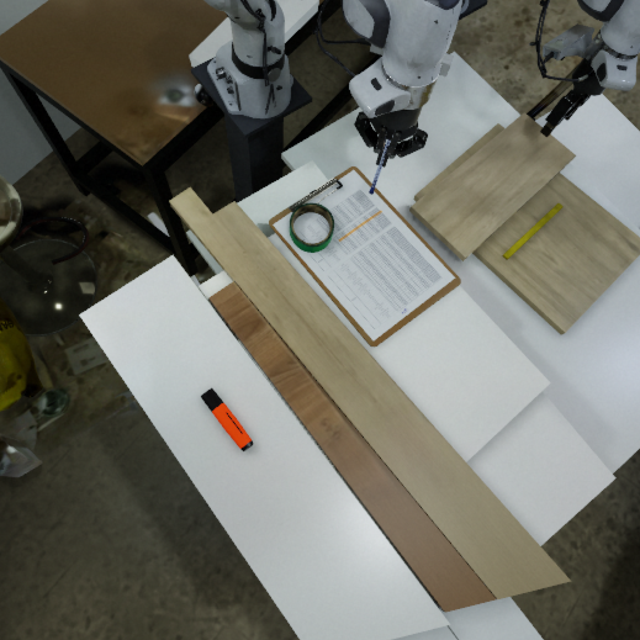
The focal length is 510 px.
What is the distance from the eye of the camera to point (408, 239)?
1007 millimetres

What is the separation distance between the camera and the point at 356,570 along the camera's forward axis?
785mm

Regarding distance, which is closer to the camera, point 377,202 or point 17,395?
point 377,202

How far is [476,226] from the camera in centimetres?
116.4

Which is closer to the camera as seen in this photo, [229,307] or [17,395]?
[229,307]

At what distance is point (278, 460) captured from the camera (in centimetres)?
83.4

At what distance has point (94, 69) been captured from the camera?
146.7 centimetres

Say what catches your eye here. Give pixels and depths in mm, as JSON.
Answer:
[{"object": "brown wooden board", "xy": [447, 581], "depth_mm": 786}, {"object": "long light wooden boards", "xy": [407, 433], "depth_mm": 862}, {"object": "green masking tape roll", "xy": [317, 207], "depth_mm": 994}, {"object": "light wooden panel", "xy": [519, 169], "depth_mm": 1227}, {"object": "white board", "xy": [350, 591], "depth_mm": 774}, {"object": "clipboard", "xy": [369, 248], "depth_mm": 994}]

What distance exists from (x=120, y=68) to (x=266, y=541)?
1.350 m

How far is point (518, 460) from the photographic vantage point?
89.7cm

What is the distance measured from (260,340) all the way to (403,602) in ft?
1.573

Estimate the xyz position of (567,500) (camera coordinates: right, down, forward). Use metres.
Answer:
(0.431, 0.313, 0.880)

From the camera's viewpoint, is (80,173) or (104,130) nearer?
(104,130)

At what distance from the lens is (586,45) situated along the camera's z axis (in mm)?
1074

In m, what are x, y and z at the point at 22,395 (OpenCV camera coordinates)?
(-1.050, 0.266, 1.793)

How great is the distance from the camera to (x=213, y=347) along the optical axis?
89.2cm

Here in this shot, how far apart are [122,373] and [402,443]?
1.604 feet

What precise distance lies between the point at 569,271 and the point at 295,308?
0.657m
